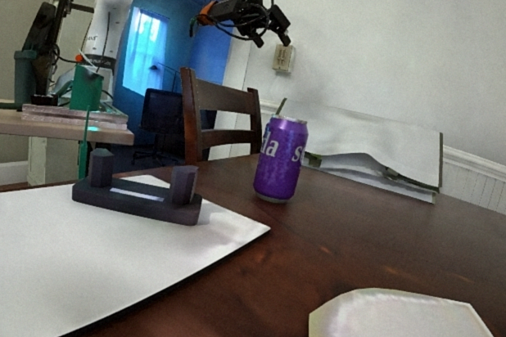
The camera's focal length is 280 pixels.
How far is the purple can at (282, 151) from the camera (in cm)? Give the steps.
True size ≈ 12.4 cm
Opposite edges: (271, 201), (290, 117)
Size in the image = sqrt((290 - 271)^2 + (201 - 117)^2) = 86 px
Depth = focal length * true size / size in the image = 280 * 12.4 / 86 = 40.4 cm
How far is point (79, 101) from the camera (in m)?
0.62
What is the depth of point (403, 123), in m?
0.73
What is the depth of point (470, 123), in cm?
75.2
